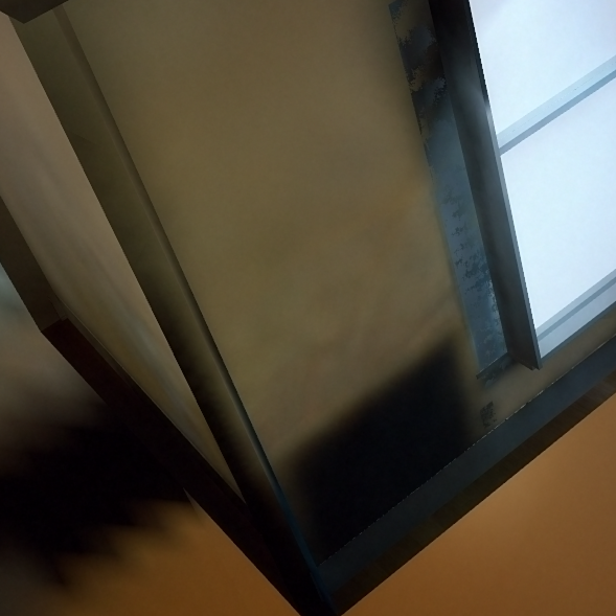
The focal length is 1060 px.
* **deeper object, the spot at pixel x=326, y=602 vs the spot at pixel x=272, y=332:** The spot at pixel x=326, y=602
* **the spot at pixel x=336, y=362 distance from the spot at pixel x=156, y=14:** 1.36 m
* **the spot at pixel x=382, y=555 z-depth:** 4.12 m
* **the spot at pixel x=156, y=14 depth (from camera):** 2.71 m
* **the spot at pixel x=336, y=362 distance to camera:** 3.57 m
